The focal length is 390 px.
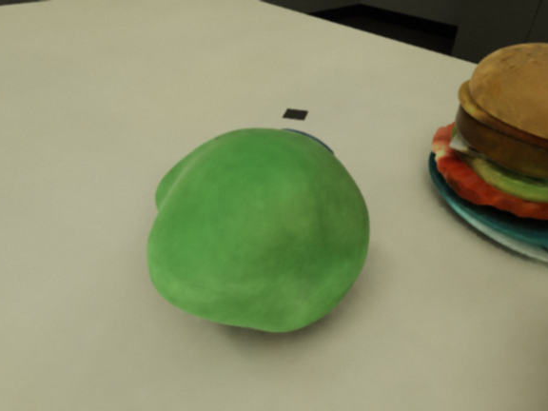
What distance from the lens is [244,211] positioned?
0.307 ft

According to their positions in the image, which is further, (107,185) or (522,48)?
(107,185)

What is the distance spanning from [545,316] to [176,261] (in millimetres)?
128

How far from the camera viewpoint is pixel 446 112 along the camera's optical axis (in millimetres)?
263

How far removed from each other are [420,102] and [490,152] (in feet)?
0.431

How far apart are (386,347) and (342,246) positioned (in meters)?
0.043

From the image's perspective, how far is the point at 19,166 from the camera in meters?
0.211

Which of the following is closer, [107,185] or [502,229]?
[502,229]

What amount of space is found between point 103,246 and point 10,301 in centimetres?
3.5

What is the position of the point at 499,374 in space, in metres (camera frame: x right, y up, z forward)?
(0.070, -0.052, 0.116)

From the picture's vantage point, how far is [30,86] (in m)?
0.299

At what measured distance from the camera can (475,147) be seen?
0.164m

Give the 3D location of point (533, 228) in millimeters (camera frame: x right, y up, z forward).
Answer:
(114, -10, 165)

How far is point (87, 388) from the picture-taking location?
117 mm

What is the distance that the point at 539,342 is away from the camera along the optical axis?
0.409ft

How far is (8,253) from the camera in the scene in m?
0.161

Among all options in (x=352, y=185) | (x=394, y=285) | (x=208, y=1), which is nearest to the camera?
(x=352, y=185)
